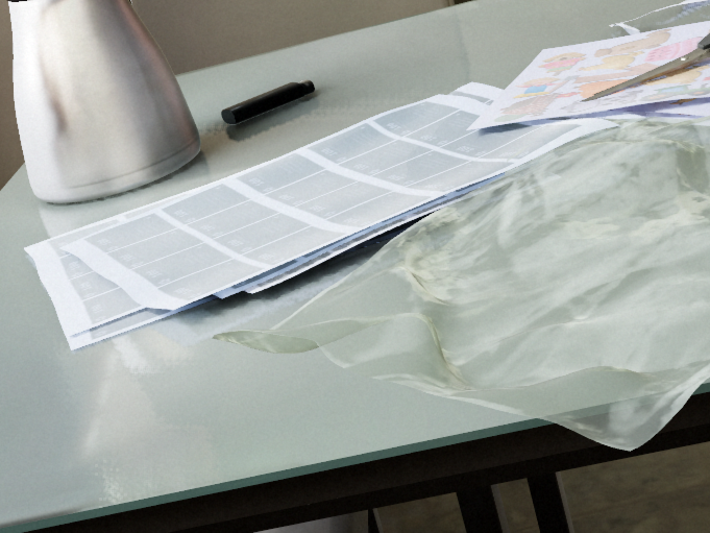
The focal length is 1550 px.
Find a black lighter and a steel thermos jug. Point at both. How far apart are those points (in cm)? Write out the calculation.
Black lighter: pixel (241, 113), depth ≈ 123.4 cm
Steel thermos jug: pixel (81, 103), depth ≈ 111.8 cm
Gap in the image plane ≈ 11.2 cm
Depth gap = 123.4 − 111.8 = 11.6 cm
Total distance = √(gap in the image plane² + depth gap²) = √(11.2² + 11.6²) = 16.1 cm
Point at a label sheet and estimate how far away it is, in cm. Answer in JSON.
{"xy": [221, 216], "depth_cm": 98.8}
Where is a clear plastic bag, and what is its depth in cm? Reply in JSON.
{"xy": [471, 308], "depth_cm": 72.4}
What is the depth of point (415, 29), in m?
1.41
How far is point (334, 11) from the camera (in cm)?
180.4
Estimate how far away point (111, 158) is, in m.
1.12
